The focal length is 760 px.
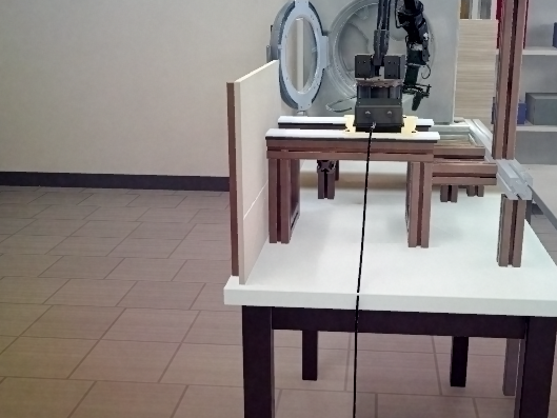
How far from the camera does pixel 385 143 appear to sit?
1.42 metres

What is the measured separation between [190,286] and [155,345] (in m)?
0.59

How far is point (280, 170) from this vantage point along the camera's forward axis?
1.46m

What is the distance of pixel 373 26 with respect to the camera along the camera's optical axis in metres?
1.92

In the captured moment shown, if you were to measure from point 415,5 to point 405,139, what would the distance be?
1.309ft

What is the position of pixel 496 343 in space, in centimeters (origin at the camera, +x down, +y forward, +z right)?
(49.3, 271.9, 79.6)

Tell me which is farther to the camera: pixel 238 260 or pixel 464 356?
pixel 464 356

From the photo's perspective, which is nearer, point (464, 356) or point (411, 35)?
point (411, 35)

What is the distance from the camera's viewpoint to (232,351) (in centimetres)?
269.8

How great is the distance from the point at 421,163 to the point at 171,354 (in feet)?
5.03

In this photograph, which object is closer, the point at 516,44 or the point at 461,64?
the point at 516,44

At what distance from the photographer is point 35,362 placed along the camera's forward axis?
263.8 centimetres

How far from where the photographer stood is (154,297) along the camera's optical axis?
320.4 cm

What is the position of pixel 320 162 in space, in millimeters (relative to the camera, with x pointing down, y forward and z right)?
(-113, 1841, 103)

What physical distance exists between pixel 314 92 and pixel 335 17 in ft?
0.63

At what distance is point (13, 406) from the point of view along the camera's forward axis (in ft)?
7.72

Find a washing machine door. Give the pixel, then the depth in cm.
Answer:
(301, 75), 174.2 cm

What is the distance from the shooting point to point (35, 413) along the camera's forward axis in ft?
7.59
